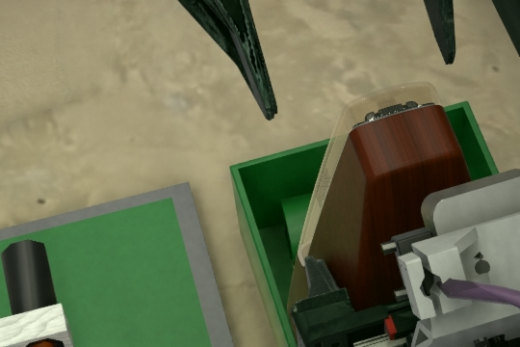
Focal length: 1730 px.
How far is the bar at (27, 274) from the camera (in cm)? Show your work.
True size ≈ 2.1 cm
Edges: (4, 280), (51, 270)
Apparent size = √((51 - 4)² + (280 - 270)²) = 48 px
Distance from the camera = focal length · true size / apparent size = 1730 · 2.1 / 48 = 75.7 cm
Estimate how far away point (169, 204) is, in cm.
100.8
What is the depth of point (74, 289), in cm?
98.2
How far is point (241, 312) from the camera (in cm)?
97.5
